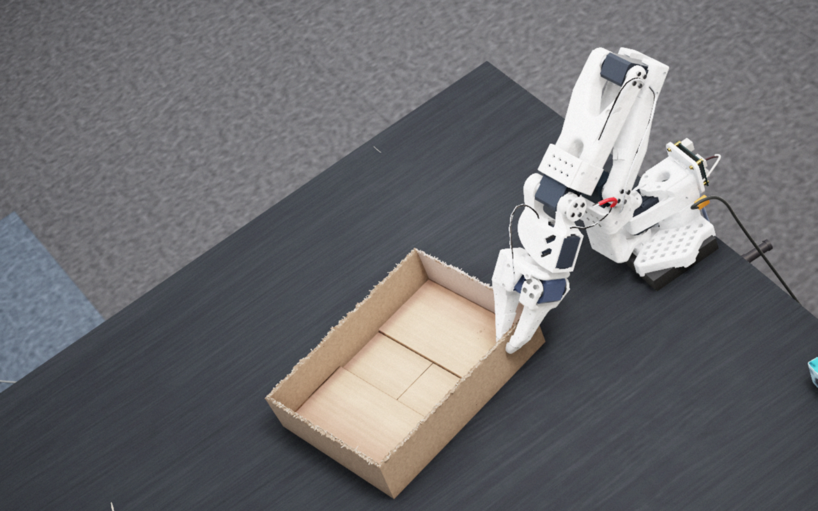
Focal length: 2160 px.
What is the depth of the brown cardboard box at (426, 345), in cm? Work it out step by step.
True span ≈ 23.8 cm
Edges: (324, 453), (486, 283)
Span in pixels = √((486 - 324)² + (453 - 283)²) = 235 px
Depth = focal length · true span / span in pixels = 2160 · 23.8 / 235 = 218.8 cm
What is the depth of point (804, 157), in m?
2.849
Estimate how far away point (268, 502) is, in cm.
211.8
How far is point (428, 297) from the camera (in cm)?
223.1
